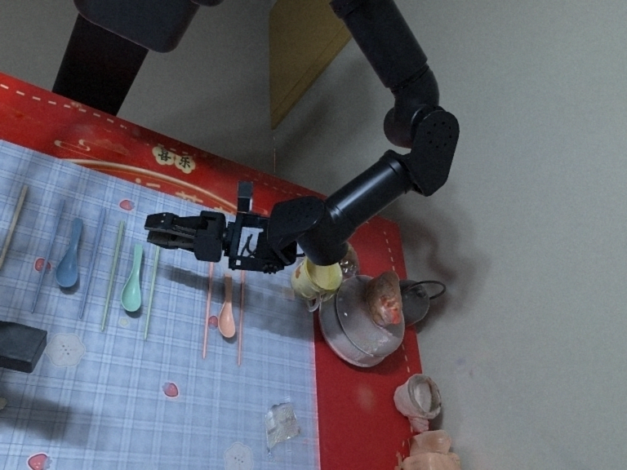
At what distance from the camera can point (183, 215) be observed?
3.685ft

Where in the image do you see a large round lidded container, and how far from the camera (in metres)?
(381, 340), 1.138 metres

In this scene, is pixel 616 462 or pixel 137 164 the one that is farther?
pixel 137 164

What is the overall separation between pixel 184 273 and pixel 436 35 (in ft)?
3.828

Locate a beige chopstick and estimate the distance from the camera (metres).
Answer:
(20,204), 0.920 metres

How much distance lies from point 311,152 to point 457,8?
822 mm

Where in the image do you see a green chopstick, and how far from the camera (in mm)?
[151, 293], 986 mm

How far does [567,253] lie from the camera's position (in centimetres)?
109.3

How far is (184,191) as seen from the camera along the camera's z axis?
115.6cm

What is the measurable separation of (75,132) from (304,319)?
0.630 meters

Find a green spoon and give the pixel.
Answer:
(128, 294)

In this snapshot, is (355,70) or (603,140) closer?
(603,140)

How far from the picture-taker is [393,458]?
1137mm

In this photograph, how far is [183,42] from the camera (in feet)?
8.306

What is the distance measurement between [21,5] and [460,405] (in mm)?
2193

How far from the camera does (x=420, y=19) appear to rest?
1782 mm

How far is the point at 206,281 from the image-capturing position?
107.8 cm

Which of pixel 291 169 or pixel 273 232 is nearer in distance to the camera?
pixel 273 232

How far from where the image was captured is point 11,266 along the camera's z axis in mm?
869

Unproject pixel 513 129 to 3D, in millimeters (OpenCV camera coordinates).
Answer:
(505, -268, 1307)

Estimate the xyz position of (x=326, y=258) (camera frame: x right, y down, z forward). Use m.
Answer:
(0.022, 0.040, 0.886)

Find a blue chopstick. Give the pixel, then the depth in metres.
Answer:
(100, 226), 0.989 metres
